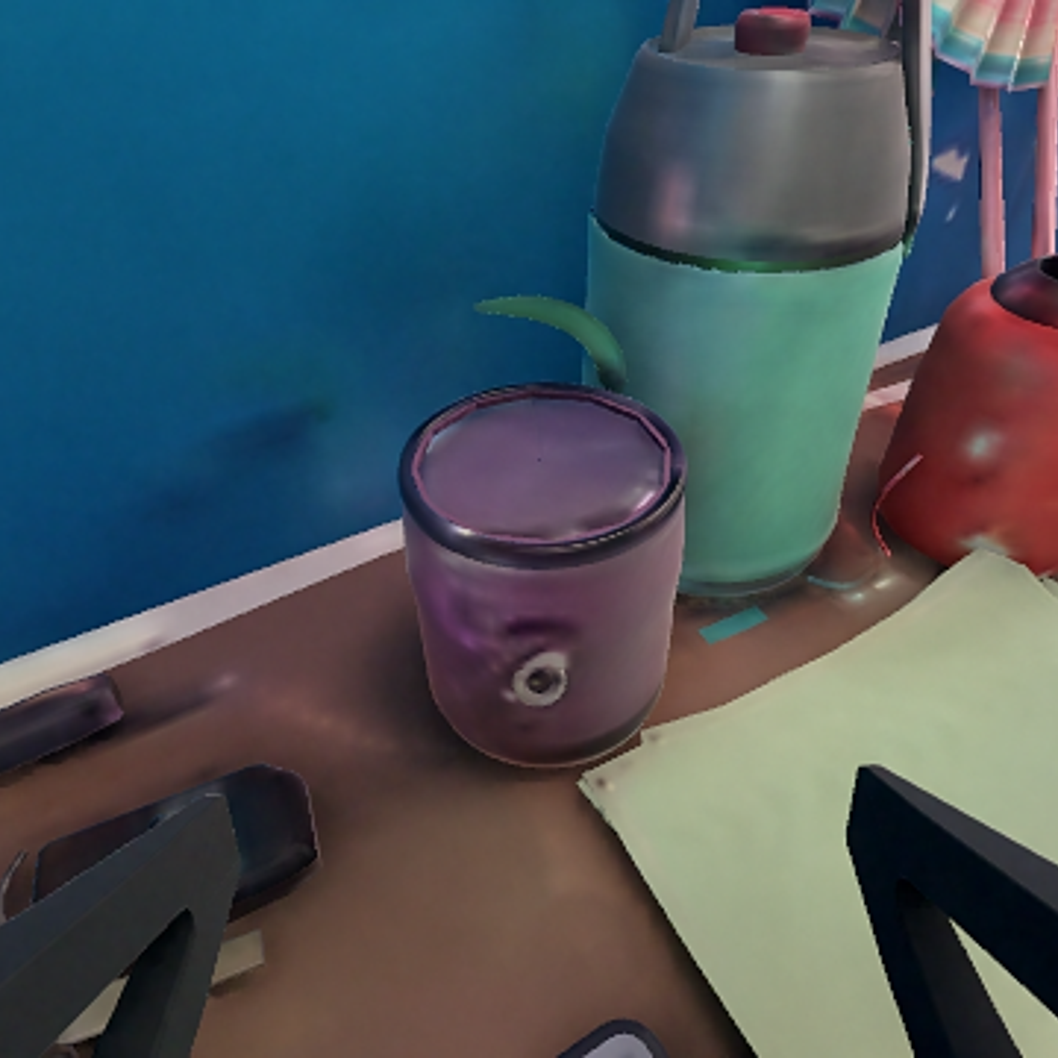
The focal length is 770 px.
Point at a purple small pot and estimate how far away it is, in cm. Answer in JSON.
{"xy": [565, 636], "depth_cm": 17.5}
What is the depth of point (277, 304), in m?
0.229
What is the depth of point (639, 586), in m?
0.176
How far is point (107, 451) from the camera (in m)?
0.228
